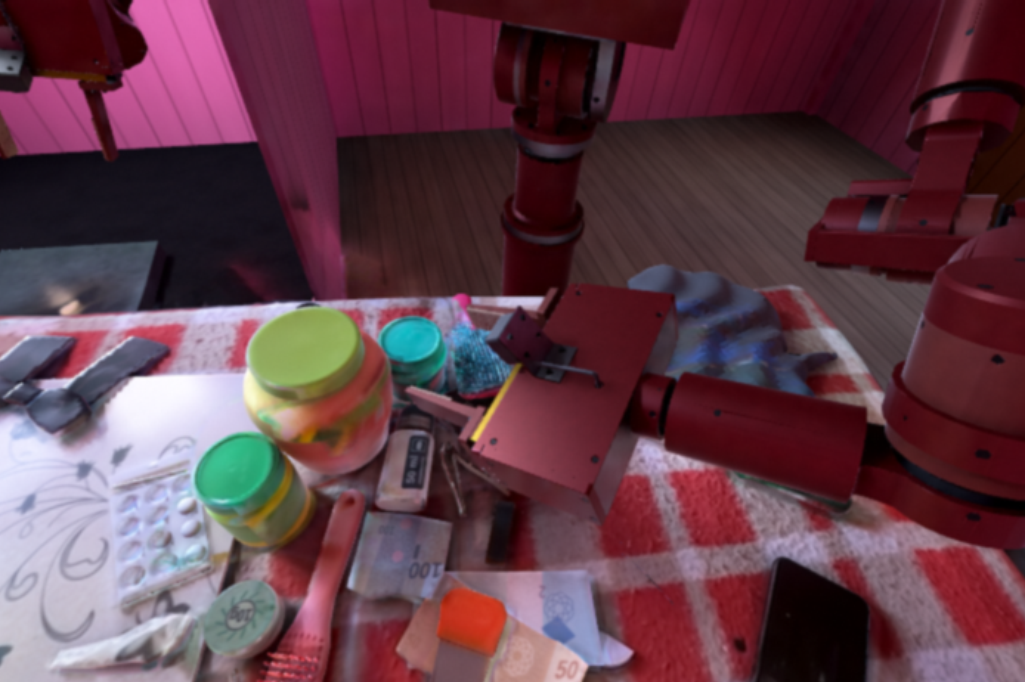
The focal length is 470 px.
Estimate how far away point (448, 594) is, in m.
0.367
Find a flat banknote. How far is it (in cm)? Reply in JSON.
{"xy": [544, 592], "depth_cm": 37.7}
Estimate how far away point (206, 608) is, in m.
0.354
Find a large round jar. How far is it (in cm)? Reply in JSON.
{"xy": [349, 422], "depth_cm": 36.5}
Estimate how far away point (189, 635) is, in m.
0.342
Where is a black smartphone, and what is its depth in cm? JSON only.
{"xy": [786, 666], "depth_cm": 34.9}
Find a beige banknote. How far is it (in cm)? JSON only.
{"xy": [542, 676], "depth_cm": 33.7}
